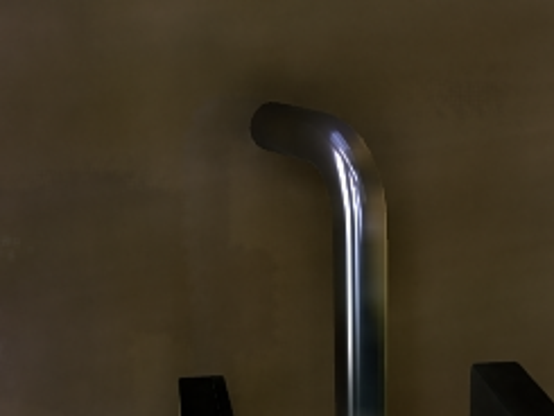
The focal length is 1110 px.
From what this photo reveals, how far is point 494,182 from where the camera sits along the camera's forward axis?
209 millimetres

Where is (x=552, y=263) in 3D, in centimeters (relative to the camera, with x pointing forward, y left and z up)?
(22.0, -5.3, -1.1)

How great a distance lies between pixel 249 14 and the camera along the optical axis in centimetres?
17.7

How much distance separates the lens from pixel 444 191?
20.4cm

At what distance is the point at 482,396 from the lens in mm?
164

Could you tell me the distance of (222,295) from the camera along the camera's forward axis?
0.184 metres

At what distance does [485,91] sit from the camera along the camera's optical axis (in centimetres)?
20.4

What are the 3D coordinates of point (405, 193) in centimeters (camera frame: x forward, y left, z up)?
(19.9, -2.3, 0.3)

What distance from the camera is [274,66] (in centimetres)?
18.1

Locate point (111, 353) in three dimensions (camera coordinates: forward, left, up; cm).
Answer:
(17.6, 2.6, -2.3)

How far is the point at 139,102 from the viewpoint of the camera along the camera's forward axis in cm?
17.0

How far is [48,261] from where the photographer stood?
0.167m
